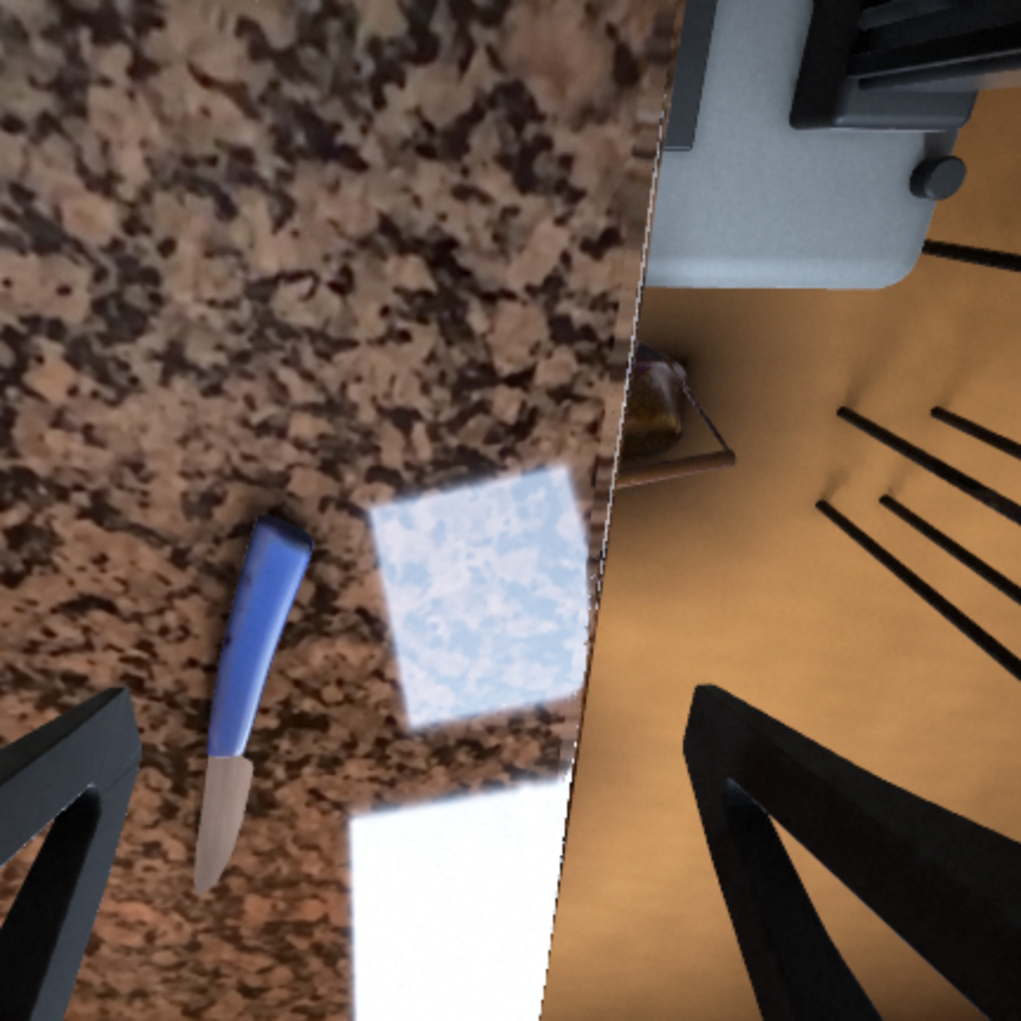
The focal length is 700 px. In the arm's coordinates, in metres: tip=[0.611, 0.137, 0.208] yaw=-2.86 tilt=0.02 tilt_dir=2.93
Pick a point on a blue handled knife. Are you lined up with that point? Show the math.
Blue handled knife: pixel (246, 672)
Going straight down, the gripper lands at: (405, 439)
Error right in the image ≈ -0.057 m
Error up in the image ≈ -0.086 m
Image right, in the arm's axes = (cos(yaw), sin(yaw)) = (cos(-2.86), sin(-2.86)) = (-0.961, -0.278)
Image up, in the arm's axes = (-sin(yaw), cos(yaw)) = (0.278, -0.961)
Move = error right × image right + error up × image up = -0.057 × (-0.961, -0.278) + (-0.086) × (0.278, -0.961) = (0.031, 0.098) m
New position = tip + move = (0.611, 0.137) + (0.031, 0.098) = (0.642, 0.235) m
Length of the move = √(0.031² + 0.098²) = 0.103 m
Lined up (within 0.02 m)? 0.103 ≥ 0.02, so no
